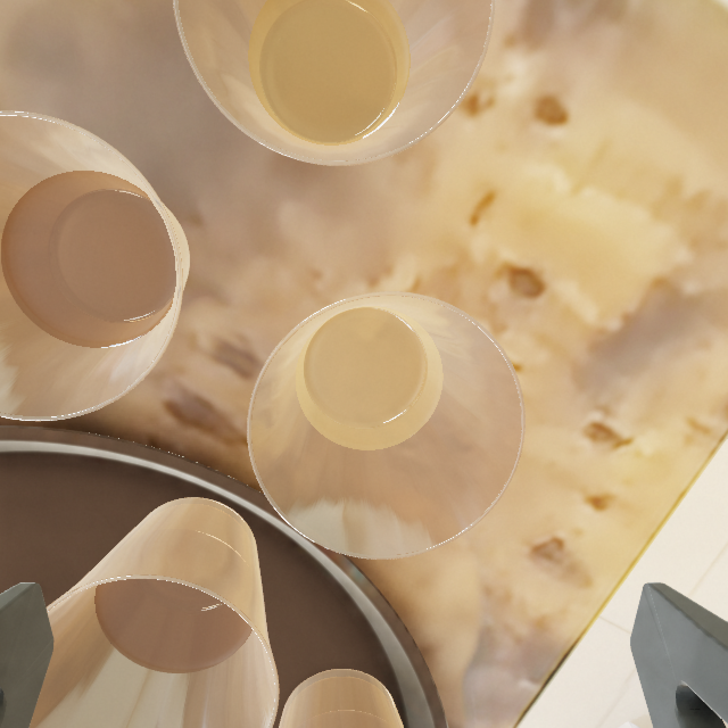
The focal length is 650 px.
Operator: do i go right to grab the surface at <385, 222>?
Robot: Yes.
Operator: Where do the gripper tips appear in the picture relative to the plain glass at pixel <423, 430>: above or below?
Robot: Below.
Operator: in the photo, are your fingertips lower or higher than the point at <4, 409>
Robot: Lower.
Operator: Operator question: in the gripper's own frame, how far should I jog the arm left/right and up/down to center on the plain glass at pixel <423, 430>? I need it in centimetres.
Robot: 2.7 cm to the right, 4.2 cm down.
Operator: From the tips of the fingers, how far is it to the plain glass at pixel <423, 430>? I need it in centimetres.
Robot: Around 13.9 cm.
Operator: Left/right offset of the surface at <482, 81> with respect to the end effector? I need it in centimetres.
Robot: 5.0 cm to the right.
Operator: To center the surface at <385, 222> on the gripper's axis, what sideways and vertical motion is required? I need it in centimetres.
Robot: 1.3 cm to the right, 2.6 cm up.
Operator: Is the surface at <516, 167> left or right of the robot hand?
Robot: Right.
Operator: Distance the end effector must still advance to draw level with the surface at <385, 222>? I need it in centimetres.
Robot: Around 17.1 cm.
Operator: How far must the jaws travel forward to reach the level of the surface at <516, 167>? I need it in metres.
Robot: Around 0.179 m.
